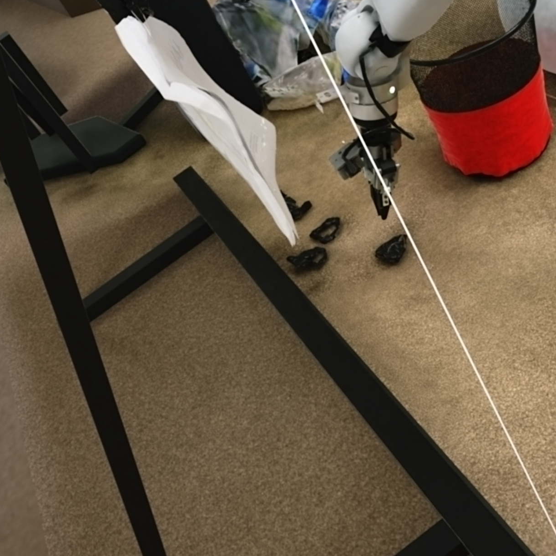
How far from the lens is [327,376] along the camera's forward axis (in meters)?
1.155

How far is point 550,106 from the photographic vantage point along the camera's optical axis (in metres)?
1.361

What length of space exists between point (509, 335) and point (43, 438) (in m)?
0.864

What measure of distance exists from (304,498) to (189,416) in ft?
0.952

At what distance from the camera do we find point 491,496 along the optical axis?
906 mm

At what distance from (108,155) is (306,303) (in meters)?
0.989

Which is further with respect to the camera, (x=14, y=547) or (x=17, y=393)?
(x=17, y=393)

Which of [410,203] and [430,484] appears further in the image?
[410,203]

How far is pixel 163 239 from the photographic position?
1.642m

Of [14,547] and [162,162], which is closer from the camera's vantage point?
[14,547]

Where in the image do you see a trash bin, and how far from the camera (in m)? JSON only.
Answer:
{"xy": [479, 83], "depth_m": 1.363}

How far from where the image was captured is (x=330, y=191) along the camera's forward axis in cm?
148.6

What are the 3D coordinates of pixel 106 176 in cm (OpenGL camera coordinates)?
(-46.9, 27.7, -198.1)

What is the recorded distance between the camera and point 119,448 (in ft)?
1.873

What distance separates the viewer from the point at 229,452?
3.734 feet

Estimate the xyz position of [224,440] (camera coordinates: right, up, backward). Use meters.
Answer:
(-0.085, -0.260, -1.160)

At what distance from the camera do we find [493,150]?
1.240m

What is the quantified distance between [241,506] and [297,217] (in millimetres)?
624
